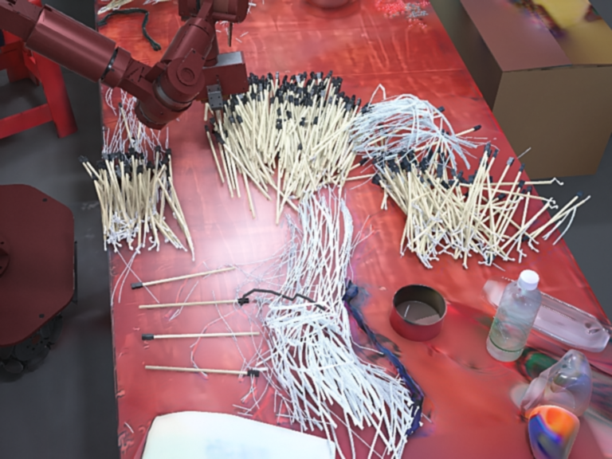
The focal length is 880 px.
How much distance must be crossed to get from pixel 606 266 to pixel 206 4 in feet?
5.346

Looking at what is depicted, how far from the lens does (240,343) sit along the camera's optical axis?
5.169ft

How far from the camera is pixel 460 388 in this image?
153.8 cm

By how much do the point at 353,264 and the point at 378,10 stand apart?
0.974 meters

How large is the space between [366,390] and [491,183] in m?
0.585

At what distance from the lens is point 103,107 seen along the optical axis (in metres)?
2.038

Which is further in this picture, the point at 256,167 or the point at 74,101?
the point at 74,101

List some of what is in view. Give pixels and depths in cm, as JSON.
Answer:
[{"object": "translucent tray", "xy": [578, 330], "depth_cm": 164.8}]

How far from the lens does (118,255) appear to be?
171.0cm

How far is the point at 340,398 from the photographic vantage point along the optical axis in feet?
4.753

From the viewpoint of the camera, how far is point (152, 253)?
1.720 meters

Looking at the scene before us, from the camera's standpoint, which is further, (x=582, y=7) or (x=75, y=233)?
(x=582, y=7)

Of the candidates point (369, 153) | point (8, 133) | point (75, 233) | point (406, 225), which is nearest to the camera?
point (406, 225)

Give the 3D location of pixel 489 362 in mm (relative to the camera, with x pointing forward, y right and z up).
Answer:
(1582, 330, -240)

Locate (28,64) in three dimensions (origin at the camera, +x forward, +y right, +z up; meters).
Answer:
(3.090, -0.975, 0.577)

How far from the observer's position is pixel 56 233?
7.565 ft

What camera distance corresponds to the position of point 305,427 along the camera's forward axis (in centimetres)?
144.9

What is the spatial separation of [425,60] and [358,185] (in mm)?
537
